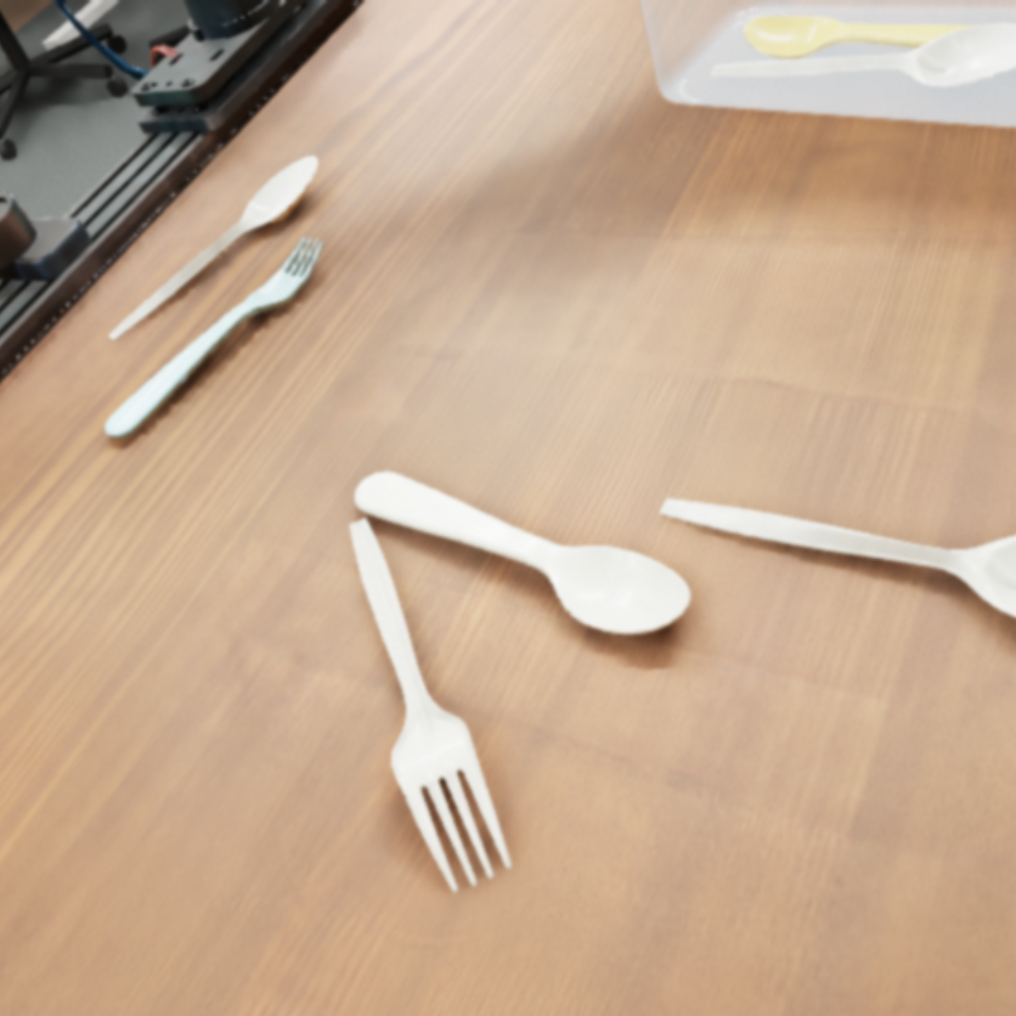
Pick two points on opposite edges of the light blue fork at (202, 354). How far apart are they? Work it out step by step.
Physical size ~ 15.6 cm
Endpoints: (114, 437), (323, 244)
Apparent size = sqrt((323 - 114)**2 + (437 - 244)**2) = 284 px
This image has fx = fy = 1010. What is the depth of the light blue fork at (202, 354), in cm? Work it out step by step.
Depth = focal length * physical size / apparent size = 1010 * 15.6 / 284 = 55.5 cm
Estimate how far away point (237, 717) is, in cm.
37.8
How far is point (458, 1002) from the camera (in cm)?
28.8
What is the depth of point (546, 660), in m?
0.354
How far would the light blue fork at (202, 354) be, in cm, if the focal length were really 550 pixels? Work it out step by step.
Depth = focal length * physical size / apparent size = 550 * 15.6 / 284 = 30.2 cm
